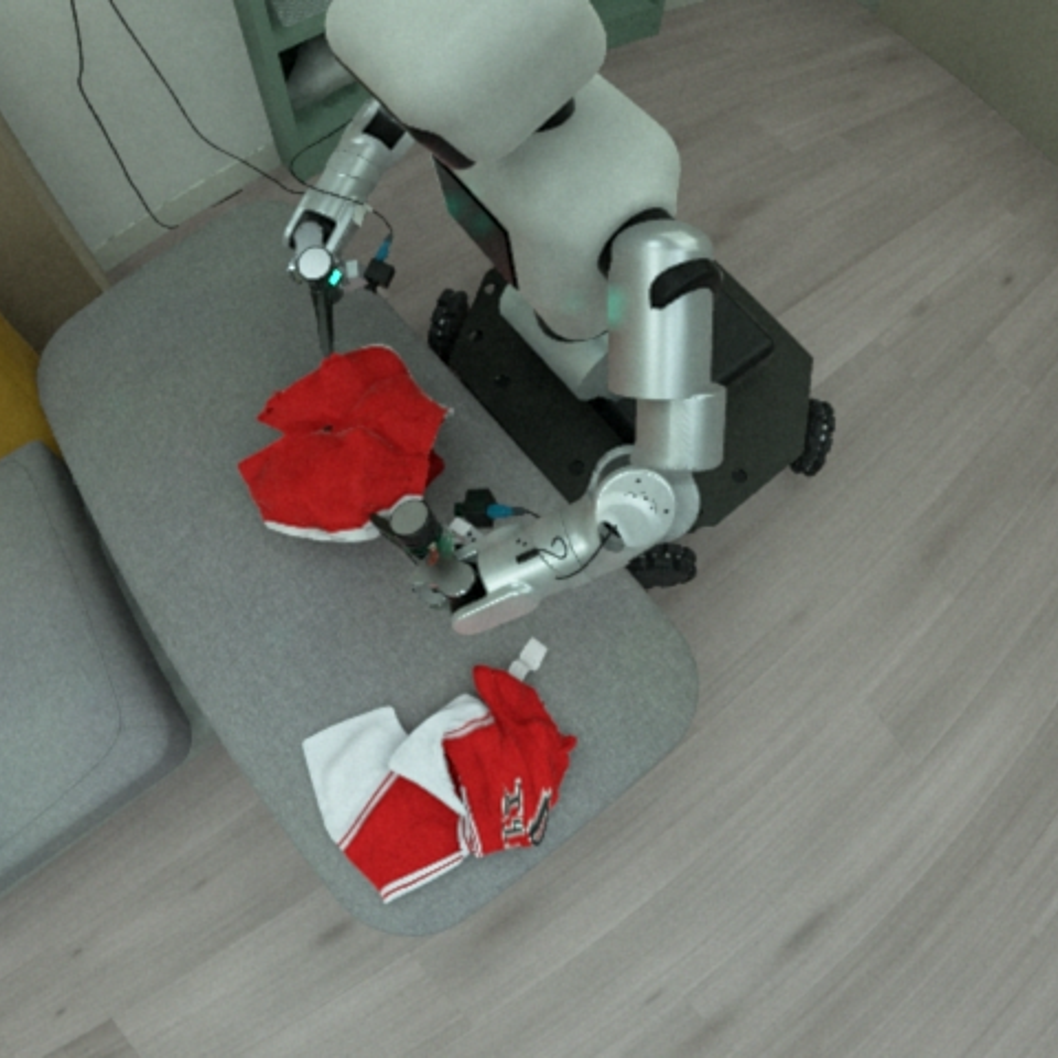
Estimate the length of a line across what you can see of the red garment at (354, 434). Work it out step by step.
Actual size ~ 25.4 cm
Opposite edges: (267, 526), (411, 376)
Apparent size = sqrt((411 - 267)**2 + (526 - 376)**2) = 208 px
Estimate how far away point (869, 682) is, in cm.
121.8
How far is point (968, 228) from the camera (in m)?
1.631
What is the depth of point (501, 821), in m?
0.768
